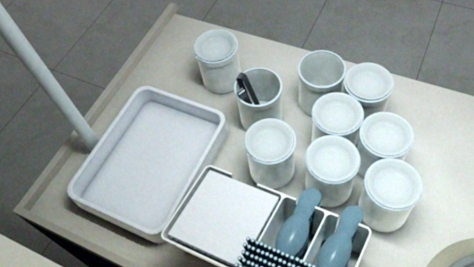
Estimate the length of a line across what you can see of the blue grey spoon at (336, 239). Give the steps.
Real span ≈ 4.2 cm
Edges: (329, 236), (351, 246)
Apparent span = √((351 - 329)² + (246 - 236)²) = 24 px
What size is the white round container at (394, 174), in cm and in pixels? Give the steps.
Real span ≈ 9.9 cm
Edges: (367, 183), (421, 183)
Apparent span = 421 - 367 = 54 px
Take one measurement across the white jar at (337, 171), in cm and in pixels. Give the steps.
Real span ≈ 9.9 cm
Edges: (306, 171), (357, 171)
Apparent span = 357 - 306 = 51 px
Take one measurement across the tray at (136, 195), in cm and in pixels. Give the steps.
Real span ≈ 32.8 cm
Edges: (111, 222), (185, 98)
Apparent span = √((185 - 111)² + (222 - 98)²) = 144 px
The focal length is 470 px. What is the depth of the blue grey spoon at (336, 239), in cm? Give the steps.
Depth = focal length · real span / apparent span = 470 · 4.2 / 24 = 82.2 cm
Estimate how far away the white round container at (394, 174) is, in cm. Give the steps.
Depth = focal length · real span / apparent span = 470 · 9.9 / 54 = 86.2 cm
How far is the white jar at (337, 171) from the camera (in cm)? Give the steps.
Depth = focal length · real span / apparent span = 470 · 9.9 / 51 = 91.2 cm
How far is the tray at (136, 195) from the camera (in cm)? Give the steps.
Depth = focal length · real span / apparent span = 470 · 32.8 / 144 = 107.1 cm
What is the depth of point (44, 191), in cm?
107.9
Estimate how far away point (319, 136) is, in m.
0.99
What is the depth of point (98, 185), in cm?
107.1
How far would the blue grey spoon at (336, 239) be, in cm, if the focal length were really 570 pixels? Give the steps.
Depth = focal length · real span / apparent span = 570 · 4.2 / 24 = 99.8 cm
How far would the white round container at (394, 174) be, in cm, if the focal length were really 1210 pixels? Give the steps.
Depth = focal length · real span / apparent span = 1210 · 9.9 / 54 = 221.8 cm
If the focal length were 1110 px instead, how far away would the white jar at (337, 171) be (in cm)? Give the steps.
Depth = focal length · real span / apparent span = 1110 · 9.9 / 51 = 215.5 cm
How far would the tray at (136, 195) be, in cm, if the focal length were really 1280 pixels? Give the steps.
Depth = focal length · real span / apparent span = 1280 · 32.8 / 144 = 291.6 cm
